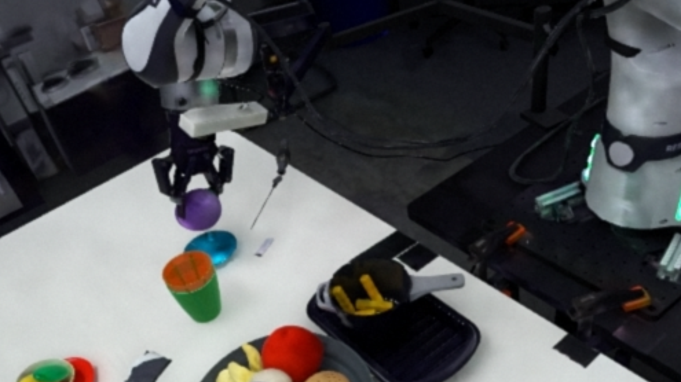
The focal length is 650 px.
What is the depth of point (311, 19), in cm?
101.7
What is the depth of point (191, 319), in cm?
102.8
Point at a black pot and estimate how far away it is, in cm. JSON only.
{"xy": [396, 322], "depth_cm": 87.1}
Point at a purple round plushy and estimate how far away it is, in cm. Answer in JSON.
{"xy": [201, 201], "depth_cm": 103.6}
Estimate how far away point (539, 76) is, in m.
1.183
